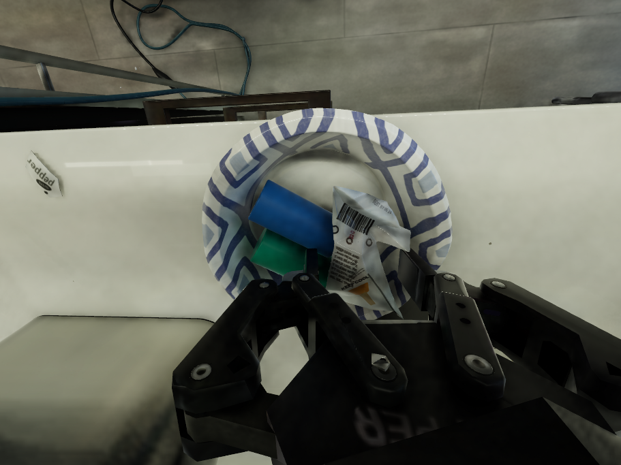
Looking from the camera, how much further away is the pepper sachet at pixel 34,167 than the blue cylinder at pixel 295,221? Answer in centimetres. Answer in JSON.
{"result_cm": 3.9}

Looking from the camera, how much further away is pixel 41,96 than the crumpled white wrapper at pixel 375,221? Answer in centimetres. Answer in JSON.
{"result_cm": 12.1}

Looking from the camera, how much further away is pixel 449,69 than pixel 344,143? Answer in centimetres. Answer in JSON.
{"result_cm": 70.8}

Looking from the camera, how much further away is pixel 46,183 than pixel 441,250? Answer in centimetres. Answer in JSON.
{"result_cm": 4.2}

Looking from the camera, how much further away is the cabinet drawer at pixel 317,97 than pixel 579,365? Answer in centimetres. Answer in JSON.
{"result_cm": 17.9}

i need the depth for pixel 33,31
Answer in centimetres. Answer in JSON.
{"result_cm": 90.2}

